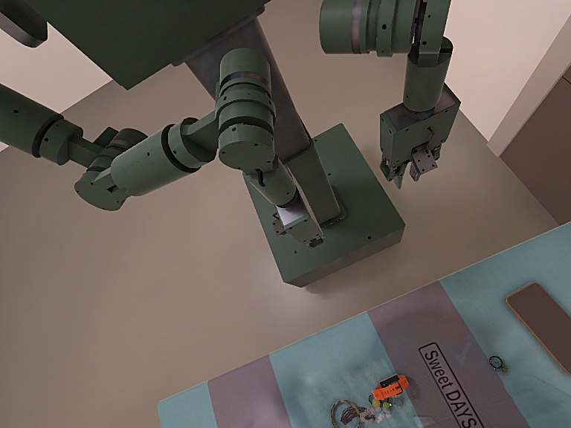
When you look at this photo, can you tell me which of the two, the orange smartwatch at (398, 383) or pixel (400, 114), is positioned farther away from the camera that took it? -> orange smartwatch at (398, 383)
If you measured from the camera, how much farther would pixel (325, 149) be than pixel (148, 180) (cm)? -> 96.7
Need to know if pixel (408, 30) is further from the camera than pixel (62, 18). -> nope
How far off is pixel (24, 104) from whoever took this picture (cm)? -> 40.9
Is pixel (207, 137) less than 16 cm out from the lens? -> nope
